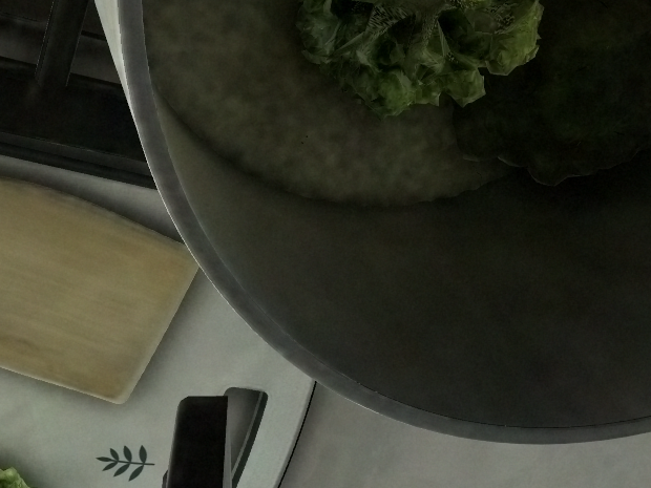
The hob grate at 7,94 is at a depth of twenty-eight centimetres.
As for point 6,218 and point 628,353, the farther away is point 6,218.
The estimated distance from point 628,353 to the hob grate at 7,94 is seventeen centimetres.
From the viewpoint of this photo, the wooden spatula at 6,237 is thirty-four centimetres away.
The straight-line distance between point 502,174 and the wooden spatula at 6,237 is fifteen centimetres.
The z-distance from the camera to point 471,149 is thirty centimetres.
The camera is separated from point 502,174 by thirty-two centimetres.
